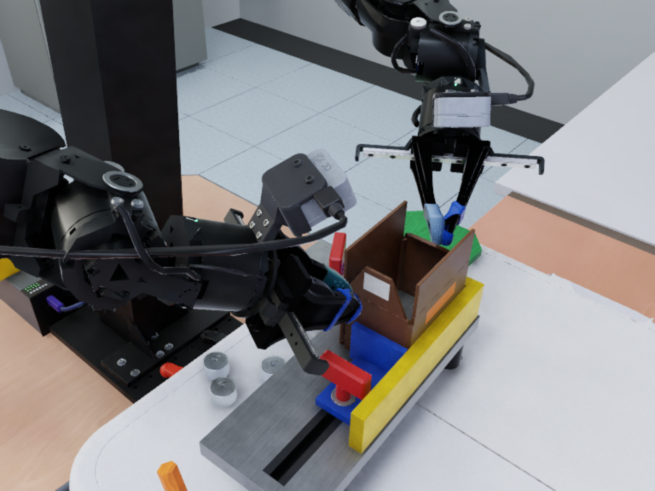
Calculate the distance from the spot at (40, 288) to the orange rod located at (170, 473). 573 millimetres
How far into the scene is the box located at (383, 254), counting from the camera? 576 millimetres
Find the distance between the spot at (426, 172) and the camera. 561 millimetres
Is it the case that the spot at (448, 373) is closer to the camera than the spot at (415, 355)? no
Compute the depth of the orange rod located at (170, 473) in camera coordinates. 420 millimetres
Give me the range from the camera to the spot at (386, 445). 566 millimetres
